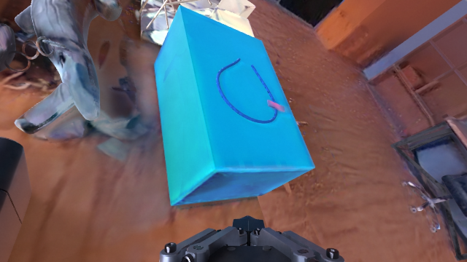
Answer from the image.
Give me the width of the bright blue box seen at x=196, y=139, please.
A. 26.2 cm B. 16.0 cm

A.

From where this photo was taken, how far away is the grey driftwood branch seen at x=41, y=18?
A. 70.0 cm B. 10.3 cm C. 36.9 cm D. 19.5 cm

C.

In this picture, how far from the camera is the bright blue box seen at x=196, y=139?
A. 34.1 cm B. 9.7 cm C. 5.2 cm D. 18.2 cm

A.

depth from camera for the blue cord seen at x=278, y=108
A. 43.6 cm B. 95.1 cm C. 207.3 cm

A.

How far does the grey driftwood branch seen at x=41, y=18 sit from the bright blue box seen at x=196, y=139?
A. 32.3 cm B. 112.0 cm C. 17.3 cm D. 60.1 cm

A.

